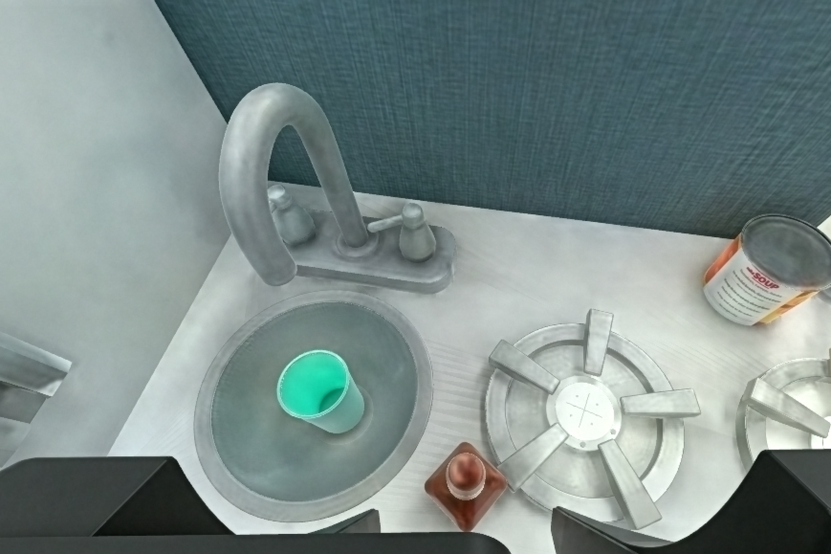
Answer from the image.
* **three-part gripper move to the tap handle at pixel 413,221:** left 34 mm / up 74 mm / forward 174 mm
* **fingertip proximity the green cup at pixel 317,373 or the reddish-brown bottle at pixel 470,481:** the reddish-brown bottle
* **gripper move toward the spout at pixel 250,234:** left 96 mm / up 88 mm / forward 74 mm
* **measured fingertip distance to the point at 788,155:** 303 mm
* **tool tip to the food can at pixel 770,244:** 270 mm
* **wrist cam up-down from the gripper's centerline to the point at 597,39:** up 179 mm
